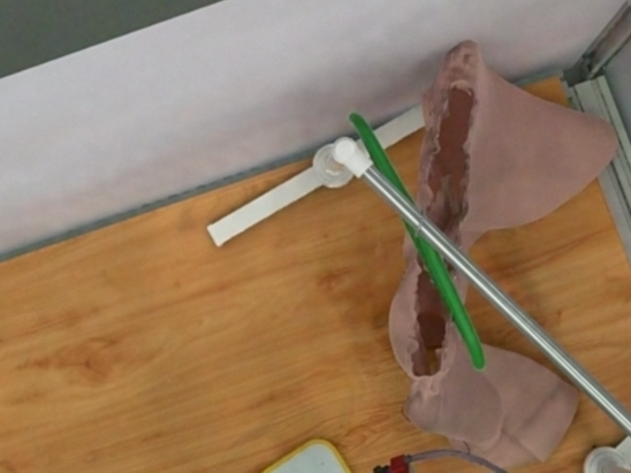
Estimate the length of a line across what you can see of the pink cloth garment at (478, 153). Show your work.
Real size ≈ 19.7 cm
Edges: (423, 120), (562, 203)
Size in pixels = √((562 - 423)² + (203 - 120)²) = 162 px
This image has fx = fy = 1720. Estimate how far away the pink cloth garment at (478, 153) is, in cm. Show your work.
Distance = focal length · real size / size in pixels = 1720 · 19.7 / 162 = 209.2 cm
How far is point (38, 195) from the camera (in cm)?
189.1
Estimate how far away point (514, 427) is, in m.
2.071
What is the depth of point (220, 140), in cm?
193.8
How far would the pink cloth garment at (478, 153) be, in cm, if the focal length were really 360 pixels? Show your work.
Distance = focal length · real size / size in pixels = 360 · 19.7 / 162 = 43.8 cm
